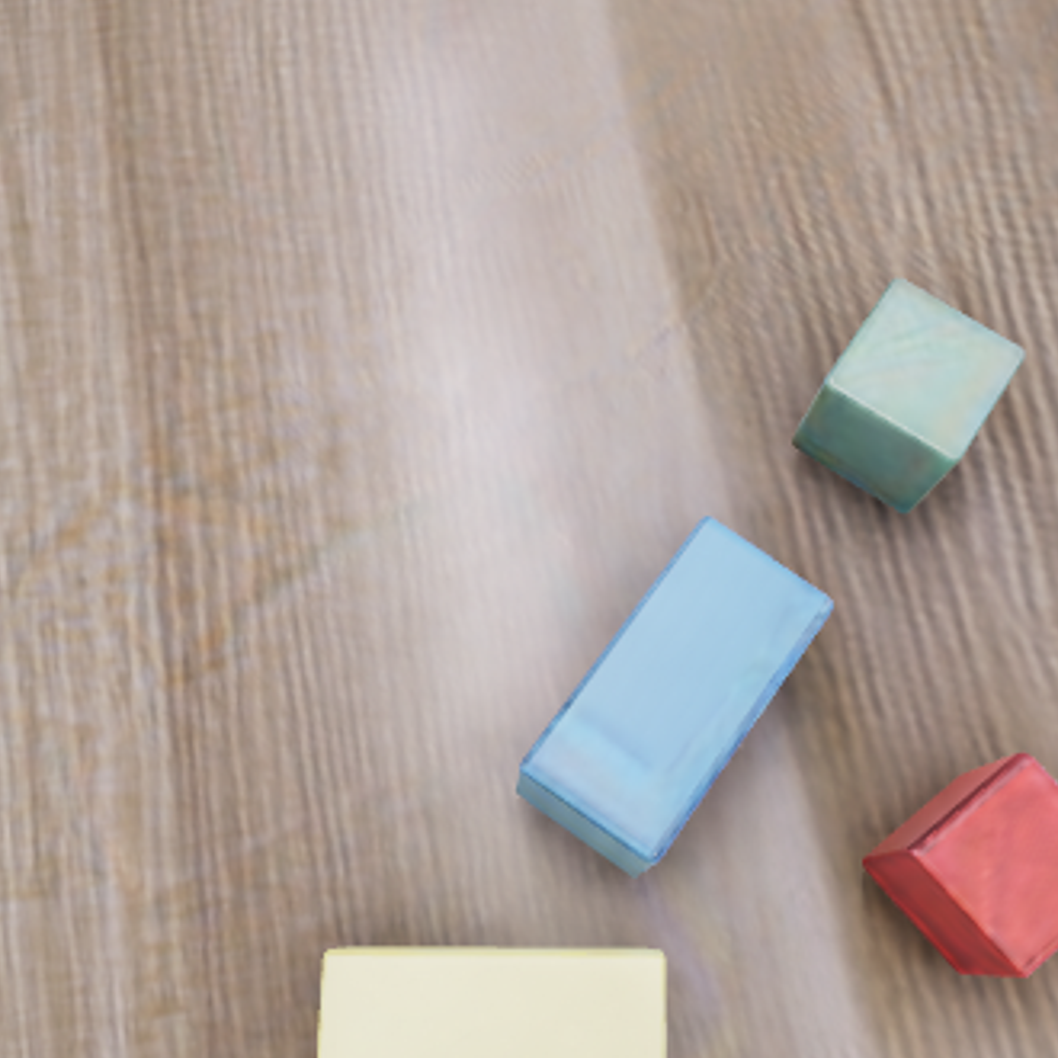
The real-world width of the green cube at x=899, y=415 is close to 3.0 centimeters.
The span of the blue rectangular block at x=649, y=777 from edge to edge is 3.0 centimeters.
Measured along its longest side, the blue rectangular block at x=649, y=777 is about 6.3 centimeters.
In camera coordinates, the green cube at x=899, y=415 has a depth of 21.7 centimeters.
